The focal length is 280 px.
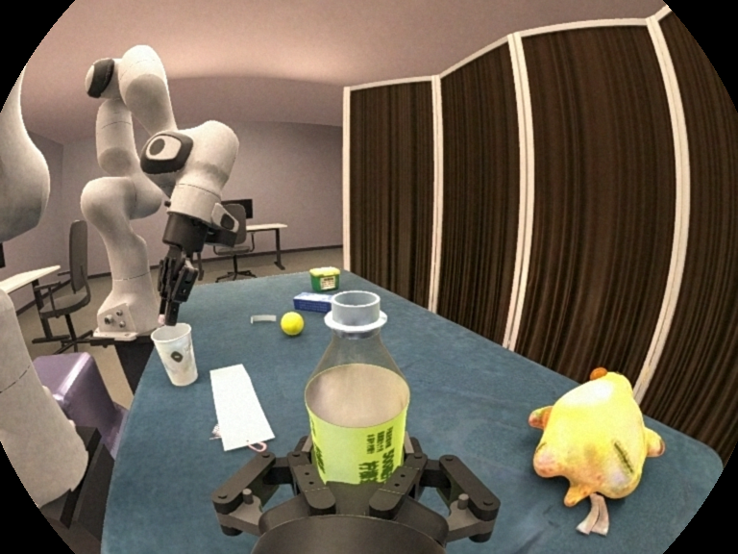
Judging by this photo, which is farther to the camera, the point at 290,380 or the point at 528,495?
the point at 290,380

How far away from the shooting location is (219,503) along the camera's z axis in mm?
84

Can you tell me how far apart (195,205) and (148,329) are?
1.329 feet

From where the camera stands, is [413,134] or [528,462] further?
[413,134]

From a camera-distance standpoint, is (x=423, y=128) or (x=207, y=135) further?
(x=423, y=128)

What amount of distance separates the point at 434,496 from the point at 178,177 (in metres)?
0.561

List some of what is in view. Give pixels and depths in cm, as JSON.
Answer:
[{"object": "clear bottle", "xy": [348, 386], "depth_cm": 13.1}, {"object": "yellow plush toy", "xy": [587, 452], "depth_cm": 16.9}, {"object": "paper tag", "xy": [234, 425], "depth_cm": 31.3}]

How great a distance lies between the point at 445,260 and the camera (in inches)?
54.33

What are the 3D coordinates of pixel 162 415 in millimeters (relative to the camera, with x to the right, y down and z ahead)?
(-310, 209, 301)

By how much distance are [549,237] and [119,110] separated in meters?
1.337

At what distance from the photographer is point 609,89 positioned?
50.1 cm

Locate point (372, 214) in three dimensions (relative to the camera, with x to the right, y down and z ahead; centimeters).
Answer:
(1.9, -34.5, 152.5)

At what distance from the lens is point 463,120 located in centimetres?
109.0

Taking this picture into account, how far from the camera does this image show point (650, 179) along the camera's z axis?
48.6 cm

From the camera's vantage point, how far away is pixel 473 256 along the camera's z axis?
1171 millimetres

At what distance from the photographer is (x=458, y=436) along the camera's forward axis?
12.14 inches

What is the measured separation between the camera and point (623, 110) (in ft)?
1.607

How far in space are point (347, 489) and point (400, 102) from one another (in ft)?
5.256
